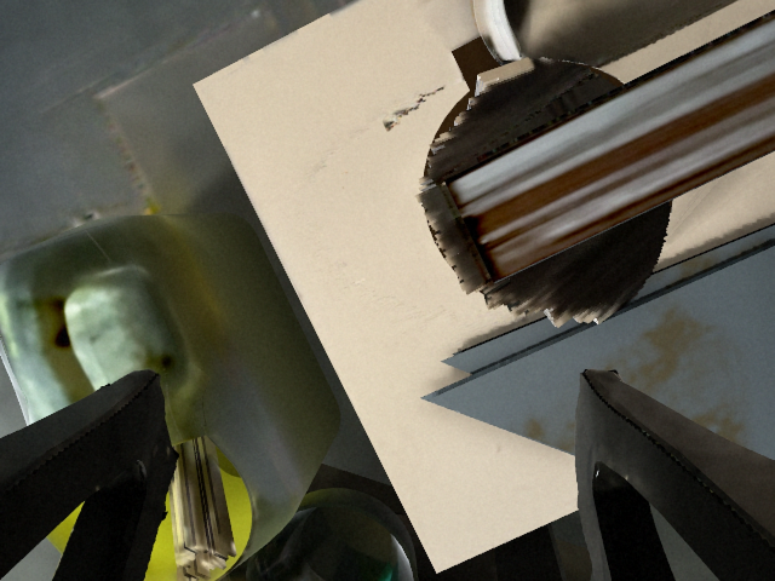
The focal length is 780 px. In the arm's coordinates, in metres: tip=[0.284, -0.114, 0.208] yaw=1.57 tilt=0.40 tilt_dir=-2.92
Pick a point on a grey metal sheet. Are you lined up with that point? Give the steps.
Grey metal sheet: pixel (477, 360)
Spot straight below the gripper: (431, 270)
Gap right in the image: about 0.021 m
Gap up in the image: about -0.039 m
Image right, in the arm's axes = (cos(yaw), sin(yaw)) = (cos(1.57), sin(1.57)) = (0.001, 1.000)
Image up, in the arm's axes = (-sin(yaw), cos(yaw)) = (-1.000, 0.001)
Move = gap right * image right + gap up * image up = 0.021 * (0.001, 1.000) + (-0.039) * (-1.000, 0.001) = (0.039, 0.021) m
Target = tip + move = (0.284, -0.114) + (0.039, 0.021) = (0.323, -0.093) m
Length of the move = sqrt(0.039^2 + 0.021^2) = 0.044 m
Lined up (within 0.02 m)? 0.044 >= 0.02, so no
